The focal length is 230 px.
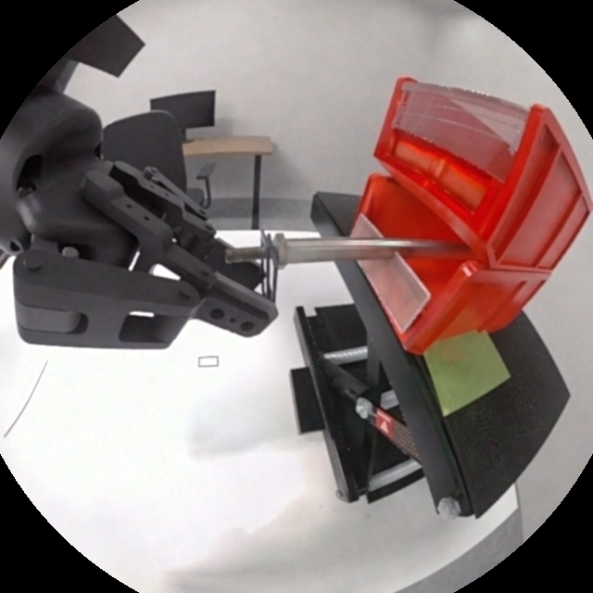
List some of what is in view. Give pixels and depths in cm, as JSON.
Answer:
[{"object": "lift", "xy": [410, 422], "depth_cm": 14.2}, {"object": "silver metal rod", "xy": [419, 251], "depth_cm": 12.7}, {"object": "red bin", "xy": [484, 179], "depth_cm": 6.5}]

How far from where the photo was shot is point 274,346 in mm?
442

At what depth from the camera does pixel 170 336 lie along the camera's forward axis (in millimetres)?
70

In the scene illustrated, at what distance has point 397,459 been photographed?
1.009 feet

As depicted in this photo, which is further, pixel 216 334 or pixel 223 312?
pixel 216 334

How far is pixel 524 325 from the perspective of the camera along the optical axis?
0.179 meters

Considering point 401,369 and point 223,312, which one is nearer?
point 223,312

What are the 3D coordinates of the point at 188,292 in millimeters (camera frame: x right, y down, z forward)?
(-34, -1, 67)

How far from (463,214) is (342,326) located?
1.386 ft

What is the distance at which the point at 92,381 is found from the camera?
315mm

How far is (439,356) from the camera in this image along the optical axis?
133 mm

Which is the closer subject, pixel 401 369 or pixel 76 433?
pixel 401 369

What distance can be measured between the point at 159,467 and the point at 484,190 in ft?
1.568

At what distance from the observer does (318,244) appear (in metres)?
0.110

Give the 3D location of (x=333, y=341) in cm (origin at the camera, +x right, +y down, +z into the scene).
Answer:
(7.4, 9.1, 45.9)

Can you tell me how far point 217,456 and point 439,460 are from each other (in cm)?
32.4

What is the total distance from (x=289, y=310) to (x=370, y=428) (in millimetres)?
305

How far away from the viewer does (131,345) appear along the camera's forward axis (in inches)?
2.37
